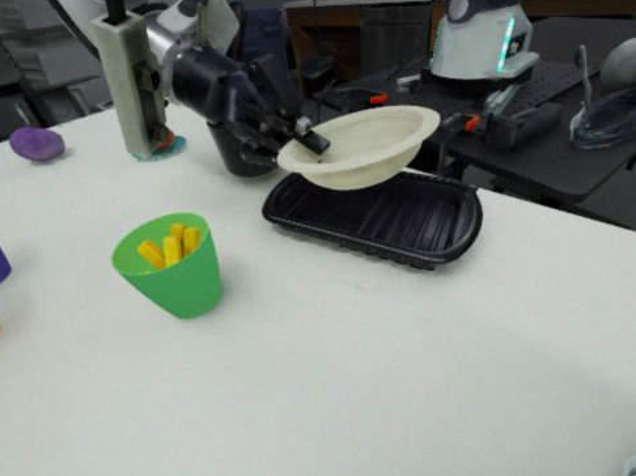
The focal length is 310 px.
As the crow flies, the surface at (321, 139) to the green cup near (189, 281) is 7.4 inches.
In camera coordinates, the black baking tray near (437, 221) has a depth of 14.1 inches.
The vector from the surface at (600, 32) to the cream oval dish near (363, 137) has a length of 45.0 inches.
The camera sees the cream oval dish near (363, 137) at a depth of 13.8 inches.
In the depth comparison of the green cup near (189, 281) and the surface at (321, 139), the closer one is the green cup near (189, 281).
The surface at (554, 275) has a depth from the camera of 11.1 inches.
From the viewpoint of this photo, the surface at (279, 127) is 12.6 inches away.
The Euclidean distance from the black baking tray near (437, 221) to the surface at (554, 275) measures 4.9 inches.
